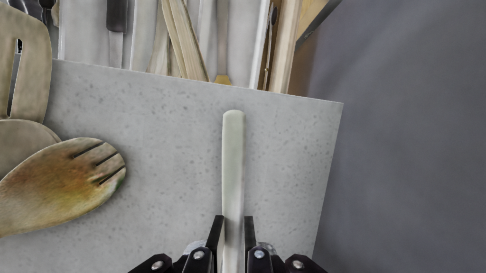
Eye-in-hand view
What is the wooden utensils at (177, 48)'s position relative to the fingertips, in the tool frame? left by 8.8 centimetres, up by 19.8 centimetres, forward by 10.9 centimetres
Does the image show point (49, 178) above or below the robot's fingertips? above
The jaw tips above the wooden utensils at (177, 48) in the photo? no
